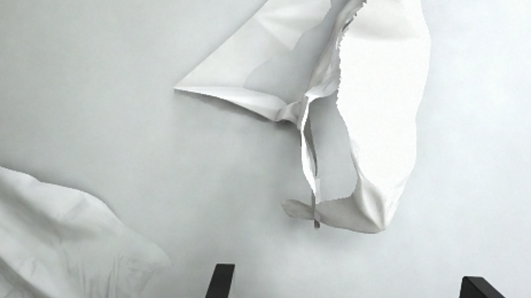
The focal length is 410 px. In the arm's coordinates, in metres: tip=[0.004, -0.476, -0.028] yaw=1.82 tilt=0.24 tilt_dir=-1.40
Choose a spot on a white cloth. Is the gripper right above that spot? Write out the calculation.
White cloth: at (72, 275)
Going straight down, the gripper lands at: (349, 227)
Offset right in the image ≈ -0.245 m
Offset up in the image ≈ -0.096 m
Image right, in the arm's axes = (cos(yaw), sin(yaw)) = (cos(1.82), sin(1.82)) = (-0.247, 0.969)
Image up, in the arm's axes = (-sin(yaw), cos(yaw)) = (-0.969, -0.247)
Move = offset right · image right + offset up · image up = -0.245 · (-0.247, 0.969) + (-0.096) · (-0.969, -0.247) = (0.154, -0.214) m
Target = tip + move = (0.004, -0.476) + (0.154, -0.214) = (0.158, -0.690) m
Length of the move = √(0.154² + (-0.214)²) = 0.264 m
Lined up (within 0.02 m)? 0.264 ≥ 0.02, so no
